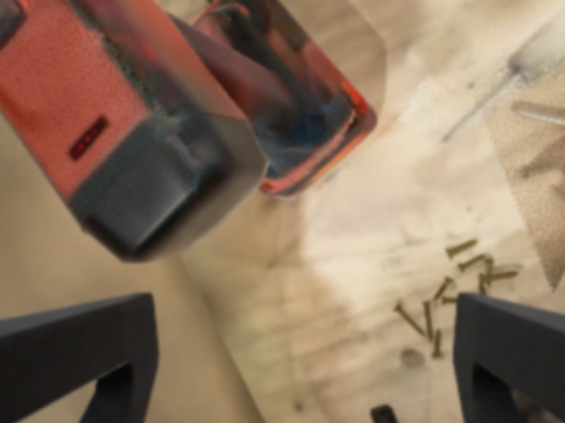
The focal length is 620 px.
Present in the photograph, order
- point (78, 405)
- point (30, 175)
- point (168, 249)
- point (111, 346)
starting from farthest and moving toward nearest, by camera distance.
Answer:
1. point (30, 175)
2. point (78, 405)
3. point (168, 249)
4. point (111, 346)

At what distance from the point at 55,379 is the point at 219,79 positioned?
0.178m

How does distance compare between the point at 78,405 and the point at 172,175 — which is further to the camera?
the point at 78,405

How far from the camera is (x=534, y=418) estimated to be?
325mm

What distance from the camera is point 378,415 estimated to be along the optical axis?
1.227ft

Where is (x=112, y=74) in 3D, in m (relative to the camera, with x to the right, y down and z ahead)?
(-0.044, -0.035, 0.165)

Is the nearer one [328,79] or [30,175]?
[328,79]

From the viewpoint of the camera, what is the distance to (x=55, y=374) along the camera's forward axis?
7.6 centimetres

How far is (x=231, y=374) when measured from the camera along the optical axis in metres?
0.406

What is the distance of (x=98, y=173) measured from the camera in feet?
0.551

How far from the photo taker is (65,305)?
0.316m

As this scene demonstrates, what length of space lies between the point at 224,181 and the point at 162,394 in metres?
0.209

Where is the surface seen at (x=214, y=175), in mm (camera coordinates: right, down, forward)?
(-17, -9, 163)

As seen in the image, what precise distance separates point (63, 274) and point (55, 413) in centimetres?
7.4

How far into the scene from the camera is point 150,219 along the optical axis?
0.542ft

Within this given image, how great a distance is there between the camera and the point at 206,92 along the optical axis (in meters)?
0.183

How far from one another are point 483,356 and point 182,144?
97 millimetres

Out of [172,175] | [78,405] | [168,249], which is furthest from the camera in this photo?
[78,405]

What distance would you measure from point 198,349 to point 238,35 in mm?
190

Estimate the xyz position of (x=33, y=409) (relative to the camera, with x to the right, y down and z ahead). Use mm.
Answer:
(-28, 22, 72)

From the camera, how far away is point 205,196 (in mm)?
165

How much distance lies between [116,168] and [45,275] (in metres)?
0.171

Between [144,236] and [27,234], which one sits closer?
[144,236]
